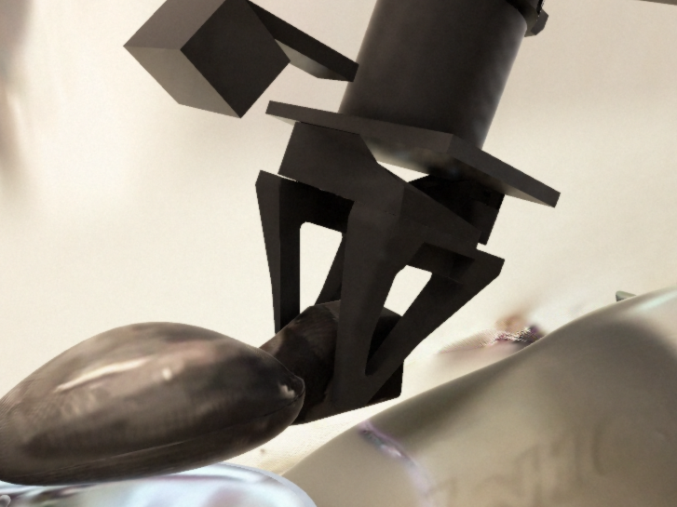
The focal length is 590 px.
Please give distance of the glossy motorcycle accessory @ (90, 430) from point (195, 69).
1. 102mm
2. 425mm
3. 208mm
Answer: 1
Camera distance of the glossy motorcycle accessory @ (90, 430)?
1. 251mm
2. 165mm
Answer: 2
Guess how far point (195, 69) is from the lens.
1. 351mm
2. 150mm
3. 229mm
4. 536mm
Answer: 2
